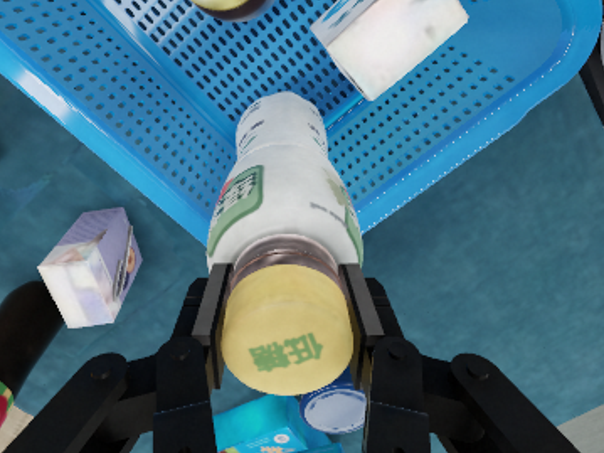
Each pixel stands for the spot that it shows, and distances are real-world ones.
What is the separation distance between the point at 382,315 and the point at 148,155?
19.0cm

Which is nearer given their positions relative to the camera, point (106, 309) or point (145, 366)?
point (145, 366)

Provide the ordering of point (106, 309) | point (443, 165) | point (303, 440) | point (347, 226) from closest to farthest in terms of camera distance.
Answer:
1. point (347, 226)
2. point (443, 165)
3. point (106, 309)
4. point (303, 440)

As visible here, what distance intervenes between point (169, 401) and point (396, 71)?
19.5cm

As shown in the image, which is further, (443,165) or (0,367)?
(0,367)

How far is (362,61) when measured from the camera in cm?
21.5

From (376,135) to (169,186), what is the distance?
0.157 meters

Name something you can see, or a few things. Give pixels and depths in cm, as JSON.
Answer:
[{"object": "blue plastic basket", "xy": [534, 44], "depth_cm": 24.4}, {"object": "white drink bottle", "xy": [280, 211], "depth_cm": 14.4}]

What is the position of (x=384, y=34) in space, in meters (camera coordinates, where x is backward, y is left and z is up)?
(-0.209, -0.043, 0.102)

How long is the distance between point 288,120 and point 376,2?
0.257 ft

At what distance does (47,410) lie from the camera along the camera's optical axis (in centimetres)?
9.1

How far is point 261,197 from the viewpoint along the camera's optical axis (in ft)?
0.484

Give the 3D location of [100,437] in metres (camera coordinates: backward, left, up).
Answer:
(-0.105, 0.052, -0.053)

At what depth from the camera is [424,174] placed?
10.27 inches

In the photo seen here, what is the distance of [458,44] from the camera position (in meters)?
0.296

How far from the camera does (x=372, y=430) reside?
0.086m

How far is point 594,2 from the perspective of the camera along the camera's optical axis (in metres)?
0.214

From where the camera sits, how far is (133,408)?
0.337 ft
